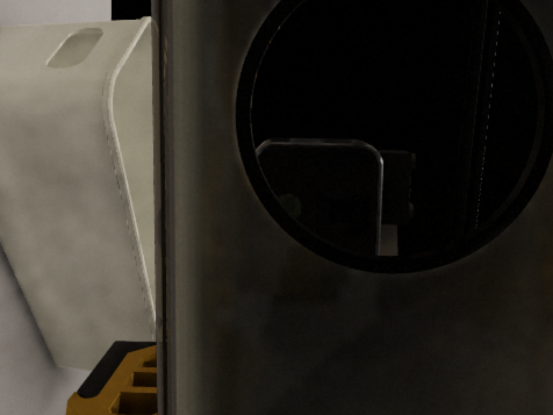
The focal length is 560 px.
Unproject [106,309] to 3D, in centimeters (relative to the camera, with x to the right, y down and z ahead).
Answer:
(-11.5, 6.9, 38.4)

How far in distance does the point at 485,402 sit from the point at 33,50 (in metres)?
0.29

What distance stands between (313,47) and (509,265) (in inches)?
46.33

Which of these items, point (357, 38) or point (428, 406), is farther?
point (357, 38)

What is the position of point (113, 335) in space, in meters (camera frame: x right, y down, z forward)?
(-0.116, 0.091, 0.404)

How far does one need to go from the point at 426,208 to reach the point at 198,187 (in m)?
1.20

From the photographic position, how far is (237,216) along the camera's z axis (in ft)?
0.31

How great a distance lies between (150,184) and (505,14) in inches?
14.08

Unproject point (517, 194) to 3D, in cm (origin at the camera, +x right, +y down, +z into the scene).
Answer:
(4.1, -0.2, 9.2)

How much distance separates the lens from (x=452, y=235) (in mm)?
1122

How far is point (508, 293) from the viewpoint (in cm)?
9.6

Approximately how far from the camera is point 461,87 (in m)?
1.18

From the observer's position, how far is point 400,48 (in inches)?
46.37

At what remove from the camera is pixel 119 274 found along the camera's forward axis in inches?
13.99

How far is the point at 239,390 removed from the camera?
3.93 inches

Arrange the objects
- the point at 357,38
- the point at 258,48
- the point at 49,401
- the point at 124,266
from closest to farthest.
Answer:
the point at 258,48
the point at 124,266
the point at 49,401
the point at 357,38

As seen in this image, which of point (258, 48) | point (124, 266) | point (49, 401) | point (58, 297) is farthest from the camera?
point (49, 401)

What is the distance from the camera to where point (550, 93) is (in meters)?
0.09

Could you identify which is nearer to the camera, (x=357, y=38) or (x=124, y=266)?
(x=124, y=266)

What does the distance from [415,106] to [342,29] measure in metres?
0.23

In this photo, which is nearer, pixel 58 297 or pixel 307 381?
pixel 307 381

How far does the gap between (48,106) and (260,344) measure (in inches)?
8.63

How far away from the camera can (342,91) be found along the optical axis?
121.6 cm
